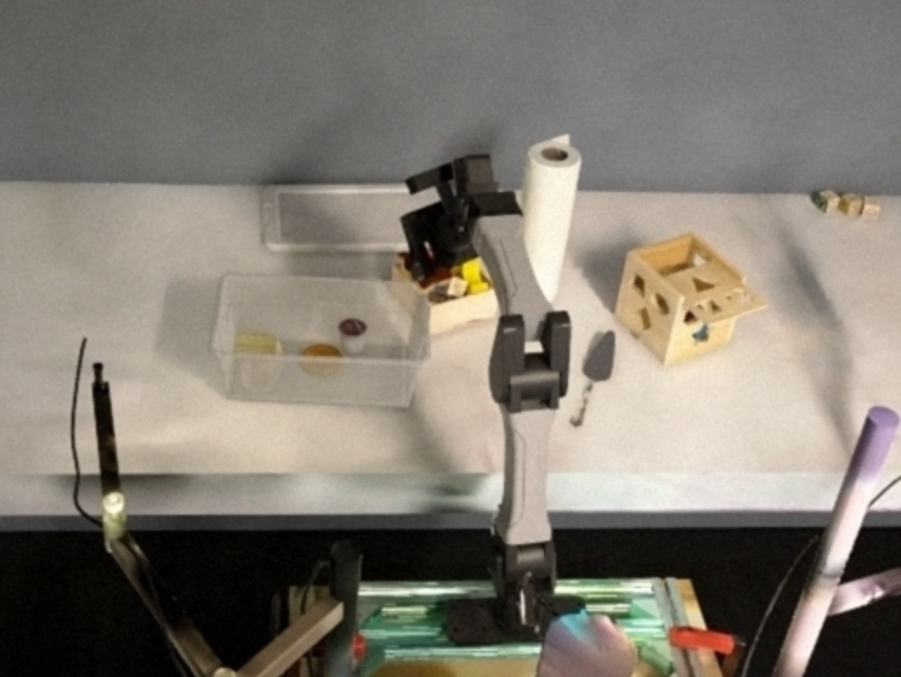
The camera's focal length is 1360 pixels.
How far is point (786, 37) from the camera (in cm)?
247.2
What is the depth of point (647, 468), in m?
2.044
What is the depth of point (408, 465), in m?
2.019
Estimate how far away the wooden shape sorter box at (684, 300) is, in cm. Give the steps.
Real size: about 23.0 cm
Opposite edges: (633, 249), (727, 343)
Size in the image = sqrt((727 - 633)^2 + (343 - 249)^2) = 133 px
Depth = focal length * real size / size in the image = 1360 * 23.0 / 133 = 235.2 cm
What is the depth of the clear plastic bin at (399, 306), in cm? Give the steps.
Real size: about 33.8 cm
Opposite edges: (209, 335), (430, 345)
Size in the image = sqrt((430 - 209)^2 + (345 - 335)^2) = 221 px
Depth = focal length * real size / size in the image = 1360 * 33.8 / 221 = 208.0 cm
